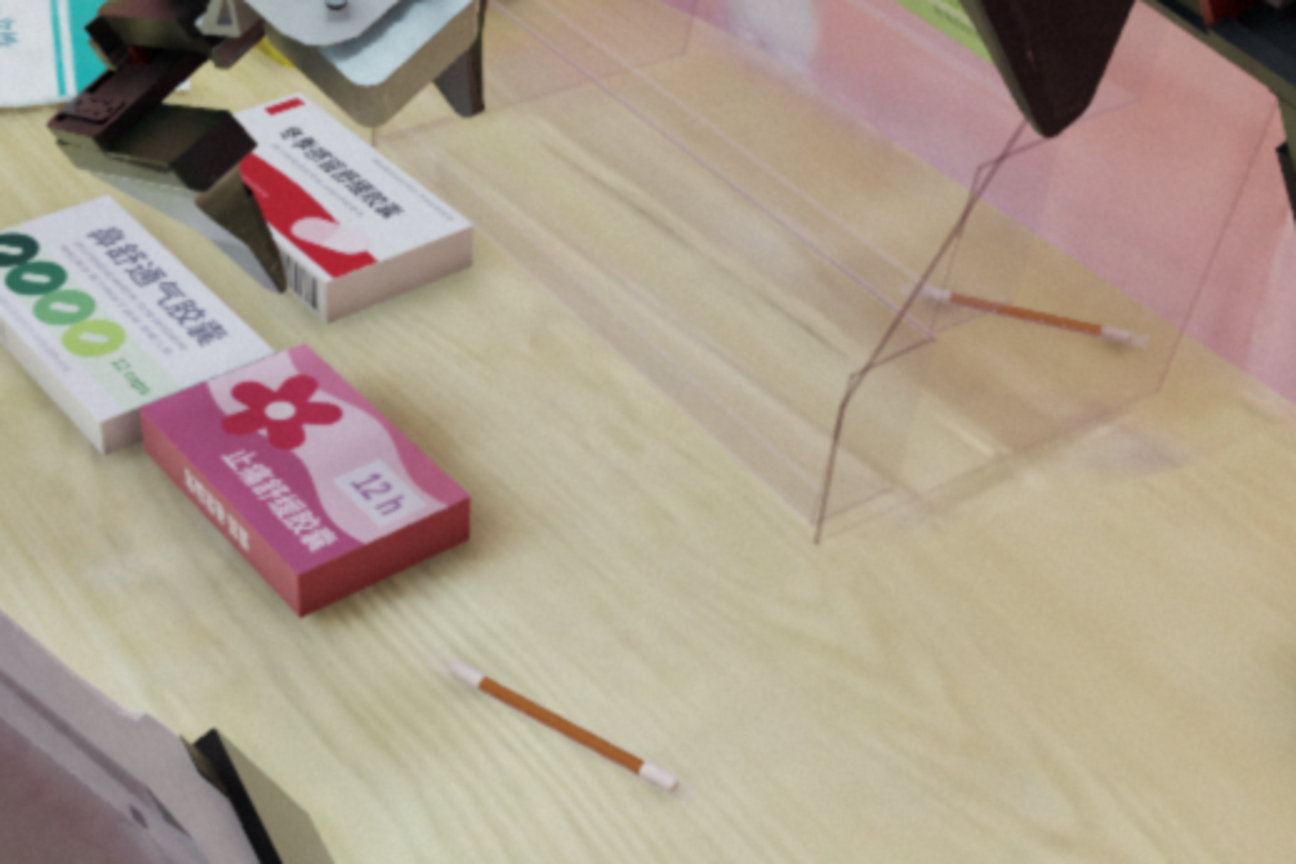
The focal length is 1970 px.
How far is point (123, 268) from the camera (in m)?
0.76
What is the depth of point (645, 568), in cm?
66.9
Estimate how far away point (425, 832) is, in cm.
58.0
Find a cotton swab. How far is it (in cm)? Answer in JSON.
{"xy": [593, 740], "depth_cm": 60.3}
